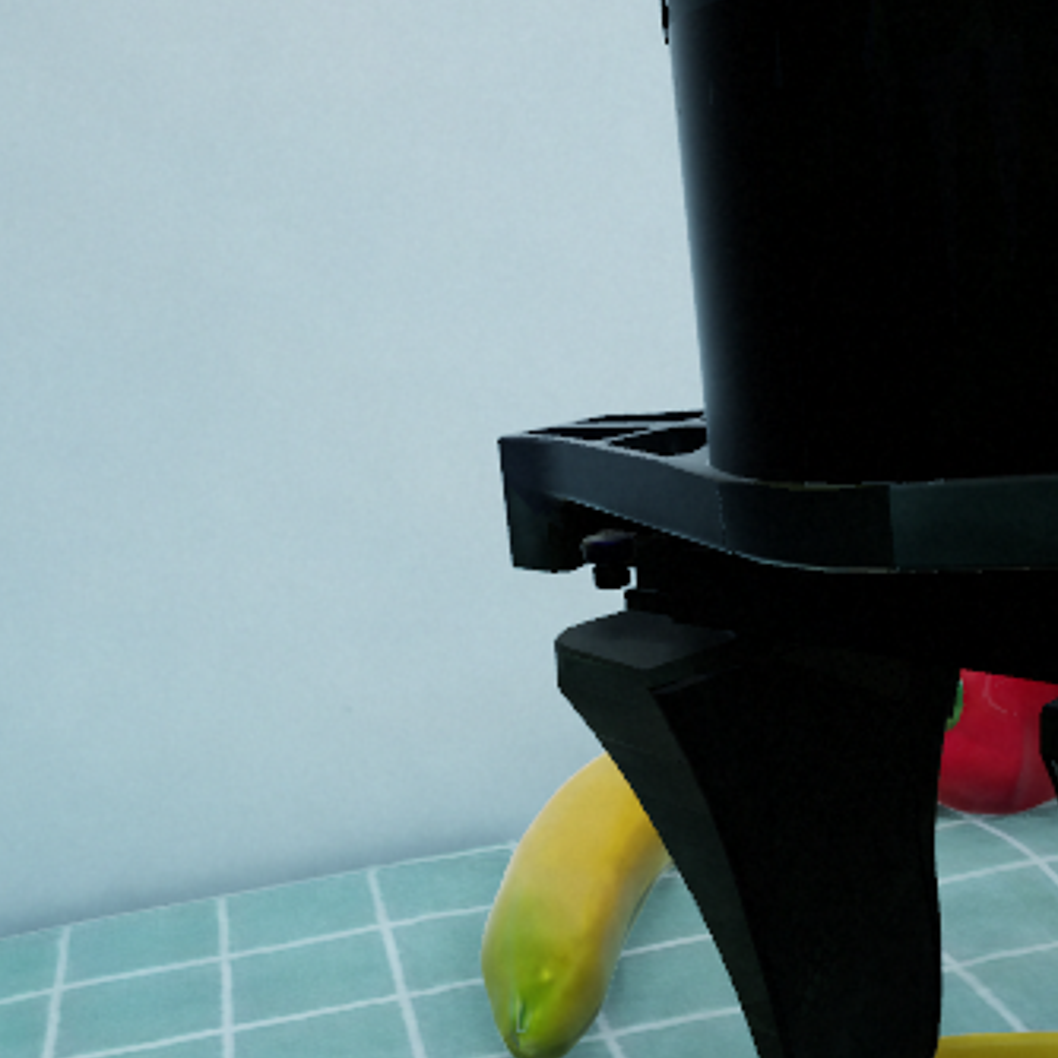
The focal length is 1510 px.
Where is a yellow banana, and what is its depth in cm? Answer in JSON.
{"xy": [603, 885], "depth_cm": 40.3}
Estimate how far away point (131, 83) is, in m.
0.425
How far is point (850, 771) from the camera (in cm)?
18.1
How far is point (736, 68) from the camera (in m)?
0.133
